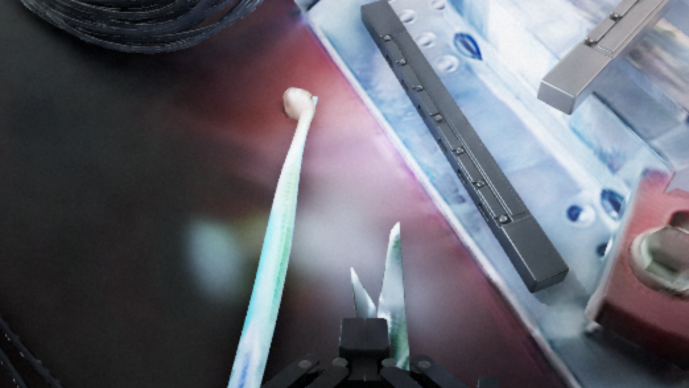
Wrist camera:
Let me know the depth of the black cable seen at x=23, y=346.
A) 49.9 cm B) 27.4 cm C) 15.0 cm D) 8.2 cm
B

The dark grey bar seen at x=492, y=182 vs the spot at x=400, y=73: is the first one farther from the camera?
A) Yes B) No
B

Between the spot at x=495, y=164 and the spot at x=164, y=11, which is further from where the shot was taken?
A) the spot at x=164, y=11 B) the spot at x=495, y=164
A

